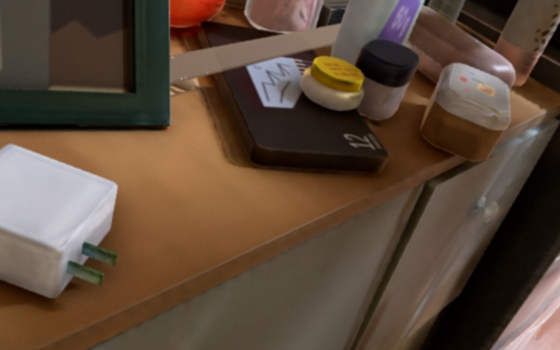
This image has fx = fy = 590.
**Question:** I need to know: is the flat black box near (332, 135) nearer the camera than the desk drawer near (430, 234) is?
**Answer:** Yes.

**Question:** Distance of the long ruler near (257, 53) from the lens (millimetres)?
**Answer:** The long ruler near (257, 53) is at a depth of 475 millimeters.

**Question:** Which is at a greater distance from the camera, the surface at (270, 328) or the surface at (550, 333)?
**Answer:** Of the two, the surface at (270, 328) and the surface at (550, 333), the farther is the surface at (550, 333).

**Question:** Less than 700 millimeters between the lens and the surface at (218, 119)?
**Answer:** Yes.

